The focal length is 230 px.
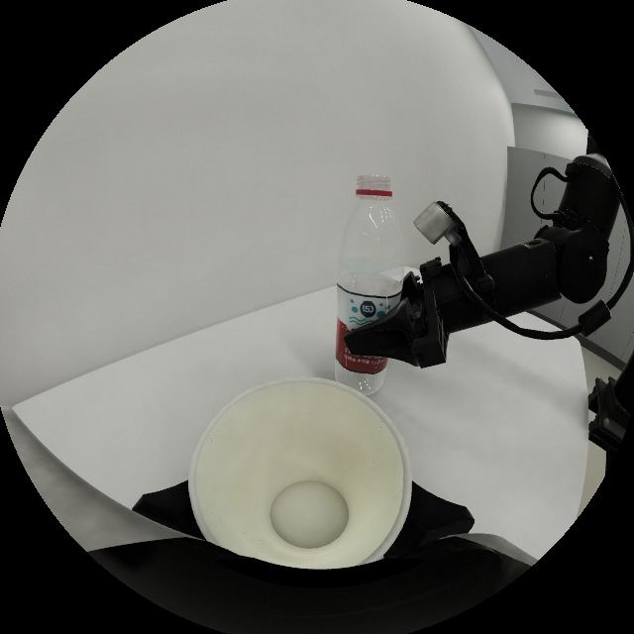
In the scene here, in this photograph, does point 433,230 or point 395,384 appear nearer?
point 433,230

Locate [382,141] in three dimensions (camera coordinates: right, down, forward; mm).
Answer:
(183, -488, 479)

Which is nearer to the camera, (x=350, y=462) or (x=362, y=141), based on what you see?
(x=350, y=462)

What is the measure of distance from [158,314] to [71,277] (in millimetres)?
186

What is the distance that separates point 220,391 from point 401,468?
249 millimetres

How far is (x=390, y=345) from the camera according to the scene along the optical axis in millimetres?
190

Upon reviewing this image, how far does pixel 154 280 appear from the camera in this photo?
0.319m

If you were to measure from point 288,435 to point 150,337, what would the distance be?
1.230ft

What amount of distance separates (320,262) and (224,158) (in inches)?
12.39

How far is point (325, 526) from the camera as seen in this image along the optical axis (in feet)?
0.365

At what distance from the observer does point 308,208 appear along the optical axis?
17.66 inches

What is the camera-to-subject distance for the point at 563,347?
275 millimetres

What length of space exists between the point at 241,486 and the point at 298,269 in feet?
1.477

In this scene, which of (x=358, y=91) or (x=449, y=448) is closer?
(x=449, y=448)

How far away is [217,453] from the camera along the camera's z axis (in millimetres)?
80

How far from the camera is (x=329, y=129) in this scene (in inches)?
15.20

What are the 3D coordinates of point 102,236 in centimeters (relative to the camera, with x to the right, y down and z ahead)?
(-34.4, -13.0, 23.1)

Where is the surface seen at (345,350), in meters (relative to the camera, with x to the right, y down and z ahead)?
(0.029, 0.034, 0.228)

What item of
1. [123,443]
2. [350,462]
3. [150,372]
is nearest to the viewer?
[350,462]

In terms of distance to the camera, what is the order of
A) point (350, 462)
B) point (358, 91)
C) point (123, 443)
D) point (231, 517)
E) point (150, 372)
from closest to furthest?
point (231, 517)
point (350, 462)
point (123, 443)
point (150, 372)
point (358, 91)

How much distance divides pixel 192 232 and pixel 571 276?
0.484 meters

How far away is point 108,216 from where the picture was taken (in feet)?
0.741

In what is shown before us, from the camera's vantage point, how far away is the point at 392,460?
2.94 inches
